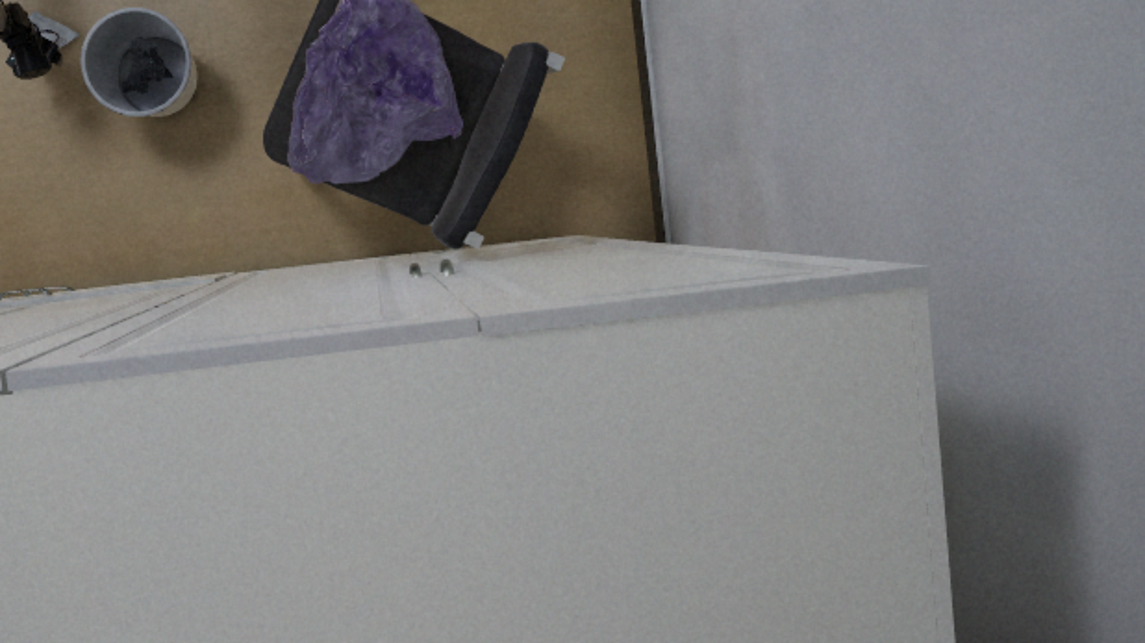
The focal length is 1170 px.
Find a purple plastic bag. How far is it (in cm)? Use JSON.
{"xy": [356, 121], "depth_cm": 230.5}
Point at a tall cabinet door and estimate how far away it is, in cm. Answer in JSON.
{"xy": [414, 301], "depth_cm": 124.5}
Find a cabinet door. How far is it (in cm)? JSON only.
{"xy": [571, 293], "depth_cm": 112.9}
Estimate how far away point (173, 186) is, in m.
2.73
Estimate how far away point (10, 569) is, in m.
0.98
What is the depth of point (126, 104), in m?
2.67
